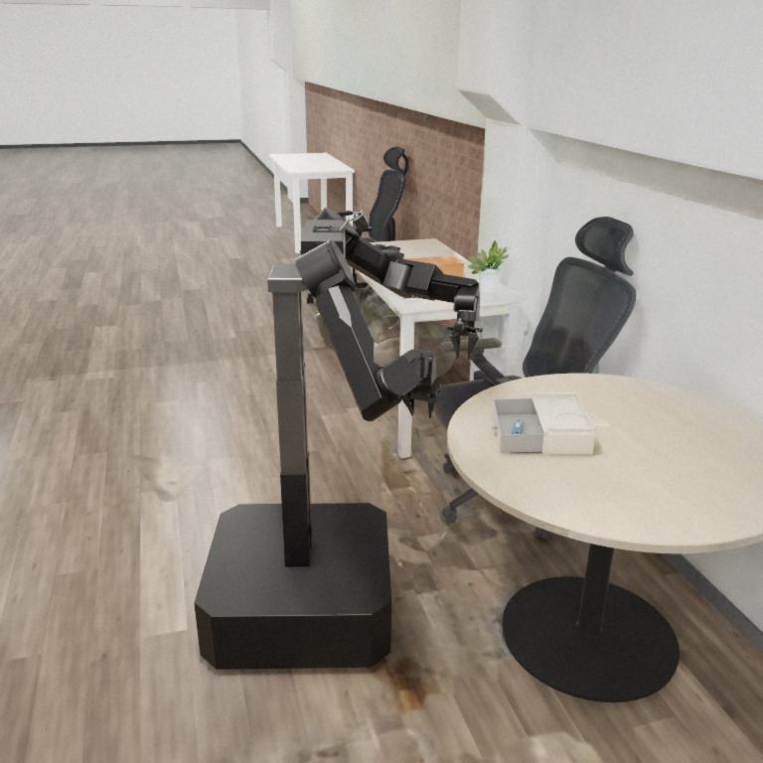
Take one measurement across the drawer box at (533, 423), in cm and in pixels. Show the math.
Real size ≈ 27.8 cm
Edges: (494, 423), (591, 423)
Size in pixels = 591 - 494 = 97 px
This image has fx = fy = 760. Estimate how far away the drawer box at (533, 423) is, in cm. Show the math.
Depth = focal length × real size / size in pixels = 760 × 27.8 / 97 = 217.8 cm
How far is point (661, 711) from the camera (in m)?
2.255
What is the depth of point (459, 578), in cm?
280.4
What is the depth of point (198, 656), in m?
2.441
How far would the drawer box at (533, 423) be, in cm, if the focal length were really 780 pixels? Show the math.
Depth = focal length × real size / size in pixels = 780 × 27.8 / 97 = 223.5 cm
